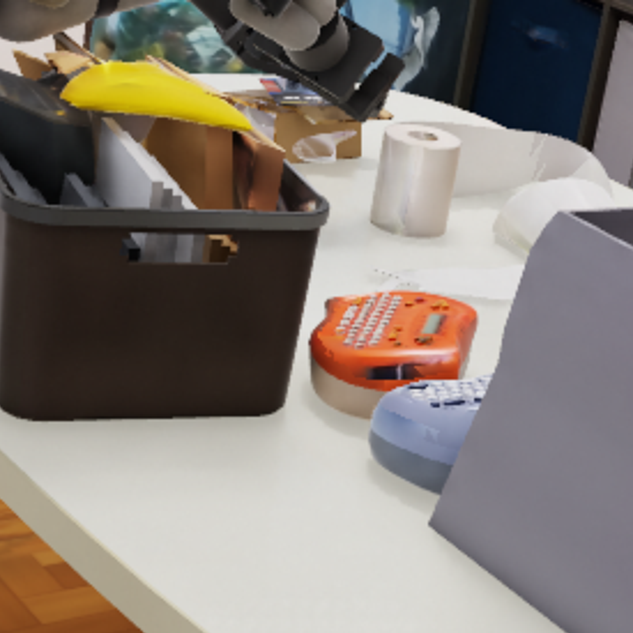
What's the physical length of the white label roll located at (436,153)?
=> about 0.3 ft
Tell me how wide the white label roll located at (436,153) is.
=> about 0.2 ft
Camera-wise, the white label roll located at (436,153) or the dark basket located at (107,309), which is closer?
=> the dark basket
